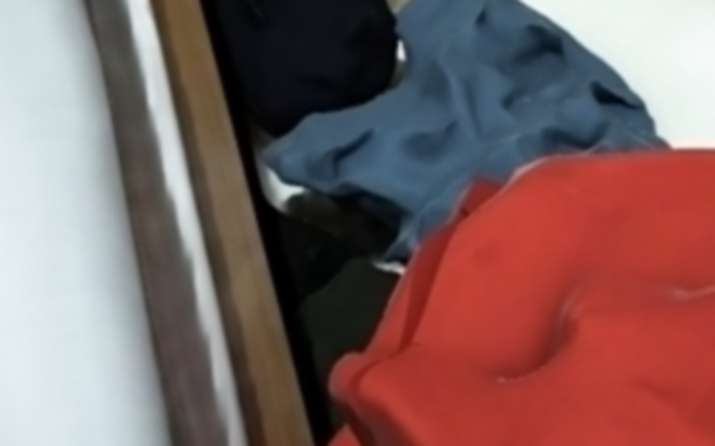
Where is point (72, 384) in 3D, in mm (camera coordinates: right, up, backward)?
(-53, -30, -270)

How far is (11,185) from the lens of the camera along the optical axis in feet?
0.976

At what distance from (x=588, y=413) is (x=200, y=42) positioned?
12.41 inches

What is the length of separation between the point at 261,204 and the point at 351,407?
454 mm

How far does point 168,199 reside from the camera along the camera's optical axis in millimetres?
425

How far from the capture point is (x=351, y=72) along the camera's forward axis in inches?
33.79

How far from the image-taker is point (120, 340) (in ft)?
0.918

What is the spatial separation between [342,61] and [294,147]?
0.078 metres

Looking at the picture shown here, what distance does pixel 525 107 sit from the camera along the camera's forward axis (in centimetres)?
81.8

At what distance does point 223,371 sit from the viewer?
1.302 feet

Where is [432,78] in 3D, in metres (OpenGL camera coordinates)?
(0.044, 0.085, -0.820)

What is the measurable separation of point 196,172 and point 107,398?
9.50 inches

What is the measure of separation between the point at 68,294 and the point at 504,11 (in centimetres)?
62.5

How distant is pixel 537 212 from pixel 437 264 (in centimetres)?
3.7

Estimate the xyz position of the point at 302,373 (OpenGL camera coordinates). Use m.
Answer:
(-0.029, -0.082, -0.768)

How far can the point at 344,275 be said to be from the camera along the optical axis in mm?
780

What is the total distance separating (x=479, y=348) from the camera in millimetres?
408

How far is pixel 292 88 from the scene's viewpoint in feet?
2.817
